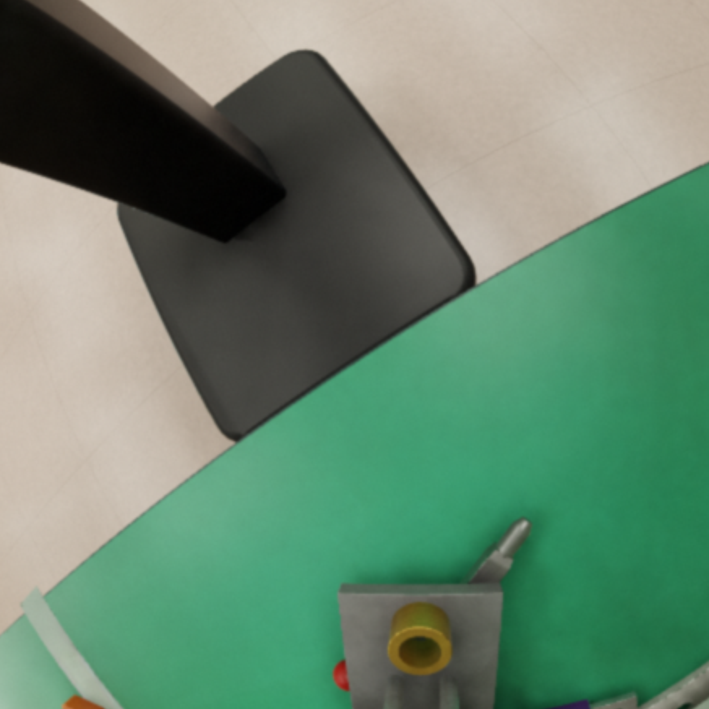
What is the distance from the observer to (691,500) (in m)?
0.135

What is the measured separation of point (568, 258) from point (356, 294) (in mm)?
632

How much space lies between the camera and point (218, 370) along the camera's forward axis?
2.776 ft

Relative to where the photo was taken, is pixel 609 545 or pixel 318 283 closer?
pixel 609 545

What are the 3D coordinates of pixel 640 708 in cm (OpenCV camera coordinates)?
(13.2, 16.8, 13.3)

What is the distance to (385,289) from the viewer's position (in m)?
0.761

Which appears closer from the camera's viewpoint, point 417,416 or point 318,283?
point 417,416

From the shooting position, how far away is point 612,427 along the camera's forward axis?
0.476 feet

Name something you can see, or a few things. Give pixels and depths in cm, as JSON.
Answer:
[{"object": "pin plate", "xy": [425, 648], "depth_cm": 13.4}]

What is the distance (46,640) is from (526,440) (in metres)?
0.366

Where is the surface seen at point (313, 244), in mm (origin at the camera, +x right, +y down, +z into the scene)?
(-76, -199, 795)

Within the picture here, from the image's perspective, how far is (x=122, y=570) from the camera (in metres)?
0.208

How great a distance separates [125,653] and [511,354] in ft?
0.922

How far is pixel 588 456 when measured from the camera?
147 millimetres

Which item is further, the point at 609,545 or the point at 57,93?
the point at 57,93

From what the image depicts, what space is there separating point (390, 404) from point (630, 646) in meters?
0.153

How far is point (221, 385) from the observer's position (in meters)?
0.844

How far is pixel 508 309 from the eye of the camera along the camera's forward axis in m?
0.156
